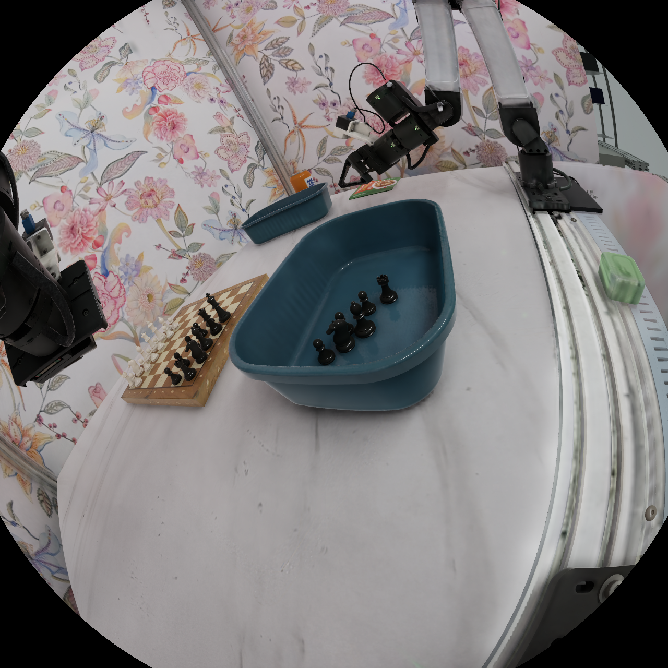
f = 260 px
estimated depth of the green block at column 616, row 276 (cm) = 12.3
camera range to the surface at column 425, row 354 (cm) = 11.8
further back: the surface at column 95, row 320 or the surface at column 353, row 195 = surface at column 353, row 195
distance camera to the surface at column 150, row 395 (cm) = 29.2
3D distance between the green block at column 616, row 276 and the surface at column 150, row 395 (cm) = 53.4
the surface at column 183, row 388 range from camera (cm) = 26.7
